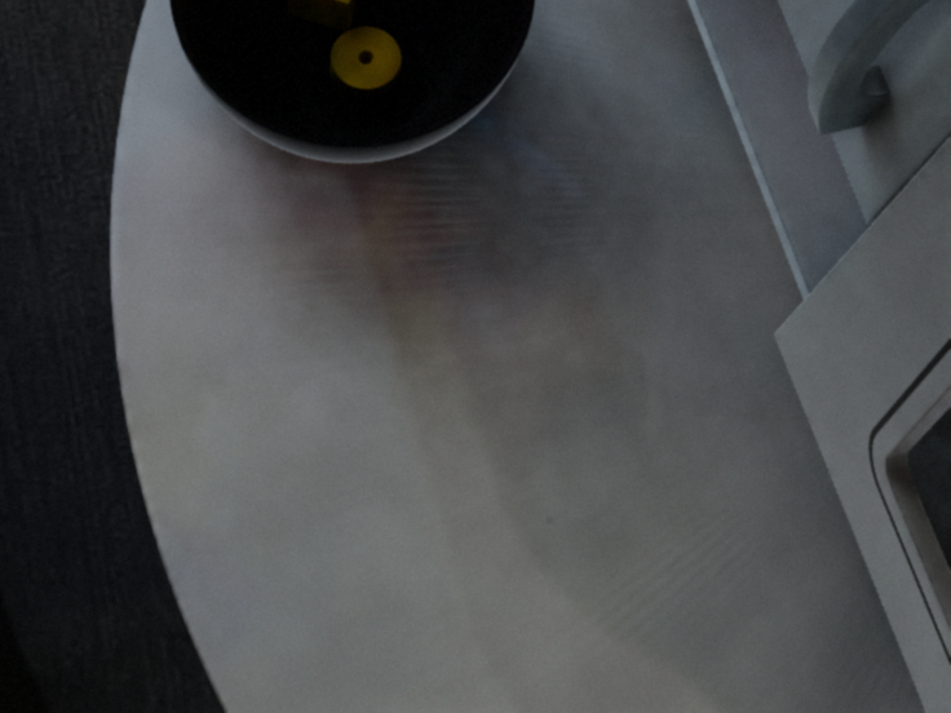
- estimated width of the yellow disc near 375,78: 3cm
